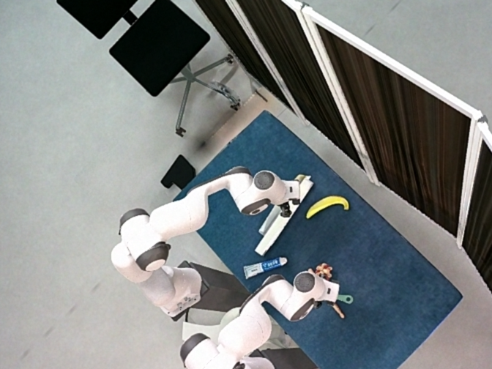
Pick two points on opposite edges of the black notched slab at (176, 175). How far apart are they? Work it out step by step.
Actual size ≈ 20.5 cm
Edge pixels: (165, 187), (189, 163)
Size in the image = √((189 - 165)² + (187 - 163)²) = 34 px
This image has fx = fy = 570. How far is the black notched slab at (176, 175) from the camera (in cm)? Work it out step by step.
Distance = focal length · actual size / size in the image = 570 · 20.5 / 34 = 343.7 cm
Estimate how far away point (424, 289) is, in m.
2.21
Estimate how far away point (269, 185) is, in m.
1.92
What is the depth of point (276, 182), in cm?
193.5
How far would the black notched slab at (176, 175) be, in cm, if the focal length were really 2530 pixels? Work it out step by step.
Distance = focal length · actual size / size in the image = 2530 · 20.5 / 34 = 1525.4 cm
